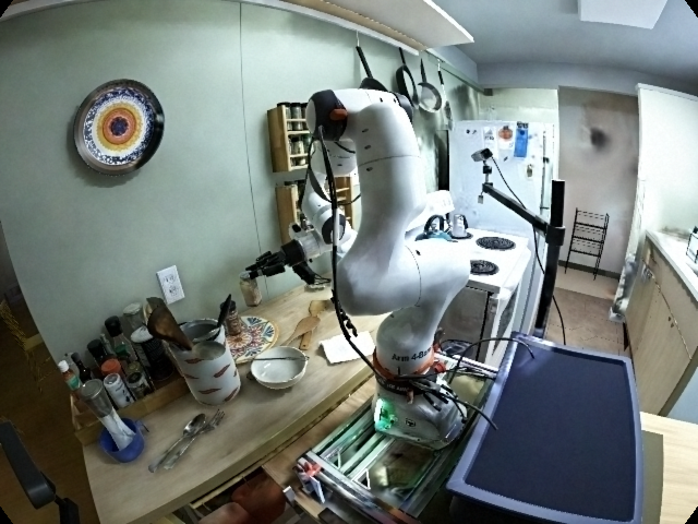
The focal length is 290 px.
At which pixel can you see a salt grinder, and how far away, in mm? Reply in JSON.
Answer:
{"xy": [116, 424], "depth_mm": 406}

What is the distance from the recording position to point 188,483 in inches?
15.70

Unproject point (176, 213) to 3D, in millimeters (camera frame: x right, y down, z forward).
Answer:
(-528, -148, 782)

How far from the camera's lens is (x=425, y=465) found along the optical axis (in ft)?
1.628

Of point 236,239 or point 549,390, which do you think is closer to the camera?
point 549,390

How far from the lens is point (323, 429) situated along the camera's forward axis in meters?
0.620

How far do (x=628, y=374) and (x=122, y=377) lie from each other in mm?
1202

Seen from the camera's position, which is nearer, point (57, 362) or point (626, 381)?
point (626, 381)

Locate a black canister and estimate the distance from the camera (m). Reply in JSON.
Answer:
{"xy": [152, 352], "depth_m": 0.633}

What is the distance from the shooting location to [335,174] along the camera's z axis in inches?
27.04

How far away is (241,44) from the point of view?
0.774 metres

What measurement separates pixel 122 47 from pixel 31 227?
1.830 ft

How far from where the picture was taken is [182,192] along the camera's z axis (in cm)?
78.3

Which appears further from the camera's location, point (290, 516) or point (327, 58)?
point (327, 58)

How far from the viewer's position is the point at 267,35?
83.2 cm

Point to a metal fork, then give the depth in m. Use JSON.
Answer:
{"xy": [180, 452], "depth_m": 0.459}

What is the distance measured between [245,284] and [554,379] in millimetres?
833

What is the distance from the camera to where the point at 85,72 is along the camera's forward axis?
17.45 inches

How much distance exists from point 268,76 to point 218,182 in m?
0.436

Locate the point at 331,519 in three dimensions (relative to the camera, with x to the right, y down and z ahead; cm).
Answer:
(-3.2, 45.2, 37.7)
